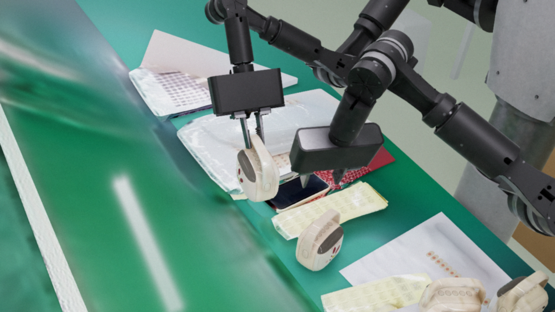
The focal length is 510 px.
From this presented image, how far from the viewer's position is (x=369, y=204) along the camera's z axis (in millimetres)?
1238

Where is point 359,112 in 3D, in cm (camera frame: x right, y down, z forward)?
(11.9, -6.4, 73.8)

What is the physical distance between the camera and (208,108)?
1.553 metres

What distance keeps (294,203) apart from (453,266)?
1.284 ft

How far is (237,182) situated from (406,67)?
64.8cm

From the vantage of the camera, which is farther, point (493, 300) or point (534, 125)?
point (534, 125)

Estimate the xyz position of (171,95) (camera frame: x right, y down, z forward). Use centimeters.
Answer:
(-32.2, -18.6, 155.3)

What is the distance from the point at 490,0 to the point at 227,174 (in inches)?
29.14

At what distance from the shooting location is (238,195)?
1266mm

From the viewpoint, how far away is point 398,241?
1.189 meters

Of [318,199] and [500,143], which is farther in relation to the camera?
[318,199]

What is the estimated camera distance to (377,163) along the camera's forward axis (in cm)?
140.9

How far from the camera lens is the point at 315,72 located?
129.9 centimetres

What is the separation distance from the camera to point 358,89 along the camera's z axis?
2.374 feet

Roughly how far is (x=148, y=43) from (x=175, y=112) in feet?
1.462

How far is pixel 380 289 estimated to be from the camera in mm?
1072

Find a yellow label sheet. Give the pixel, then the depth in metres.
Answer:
[376, 294], 1.062 metres

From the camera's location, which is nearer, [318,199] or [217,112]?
[217,112]
